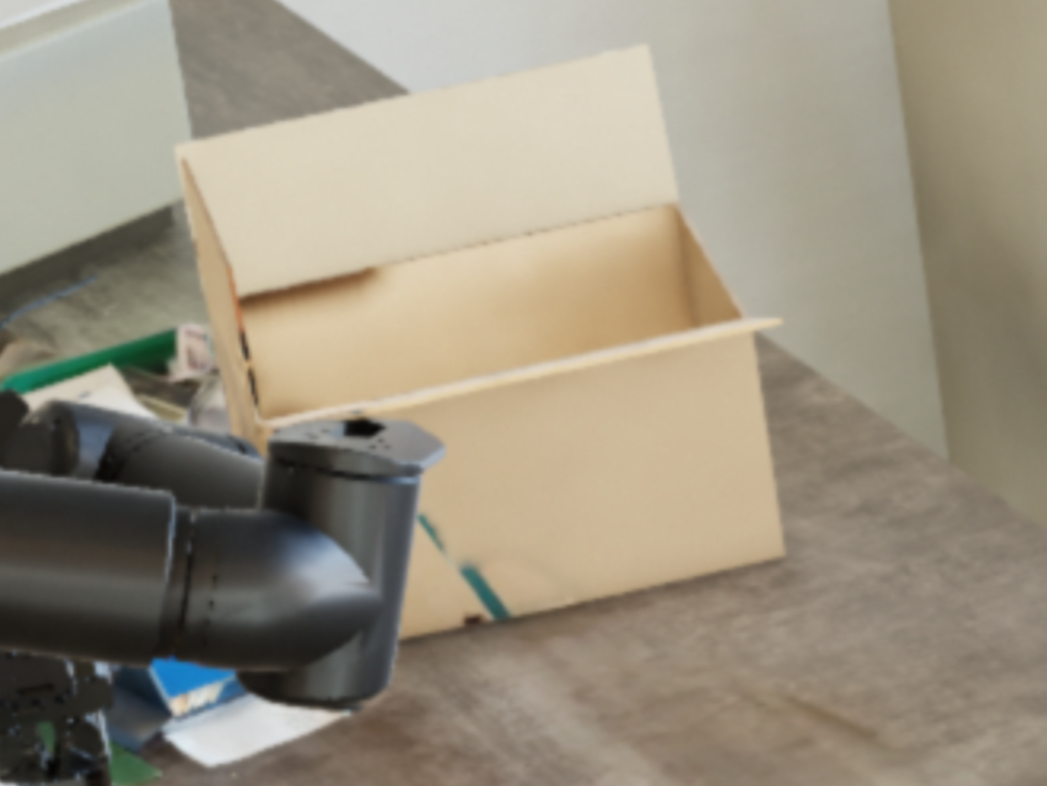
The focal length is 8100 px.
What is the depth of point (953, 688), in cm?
464.0
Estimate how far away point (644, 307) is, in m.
5.01
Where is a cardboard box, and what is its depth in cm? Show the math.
Position in the image: (561, 348)
Opposite edges: (226, 405), (738, 296)
Size in pixels = sqrt((738 - 226)^2 + (405 - 296)^2) = 523 px
Real size ≈ 31.4 cm
Distance = focal length * real size / size in pixels = 8100 * 31.4 / 523 = 486.3 cm
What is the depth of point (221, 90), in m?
5.78
